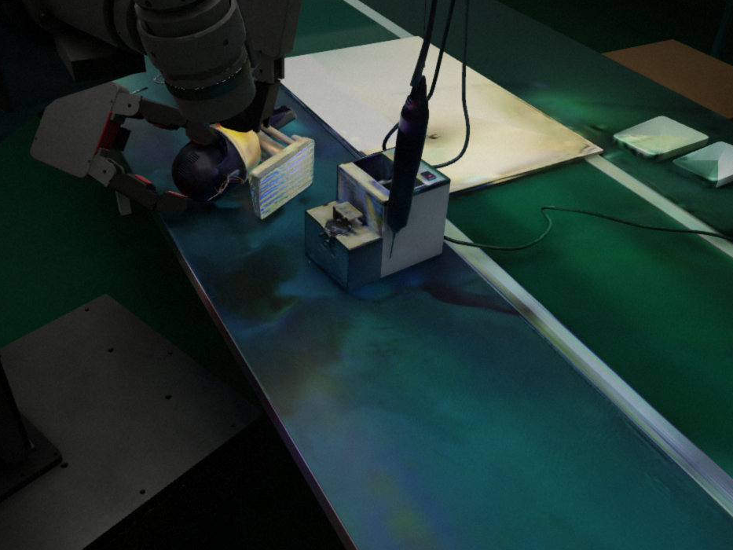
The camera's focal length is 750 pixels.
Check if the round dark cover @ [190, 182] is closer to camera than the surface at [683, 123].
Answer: Yes
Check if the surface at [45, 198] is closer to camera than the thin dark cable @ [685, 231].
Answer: No
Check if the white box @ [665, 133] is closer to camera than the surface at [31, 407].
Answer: No
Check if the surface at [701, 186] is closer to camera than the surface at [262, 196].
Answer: No
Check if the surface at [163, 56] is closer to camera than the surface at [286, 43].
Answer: Yes
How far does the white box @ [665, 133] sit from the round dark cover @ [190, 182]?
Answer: That's roughly 3.3 ft.
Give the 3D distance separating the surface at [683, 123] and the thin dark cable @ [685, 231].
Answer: Straight line: 1.6 ft.
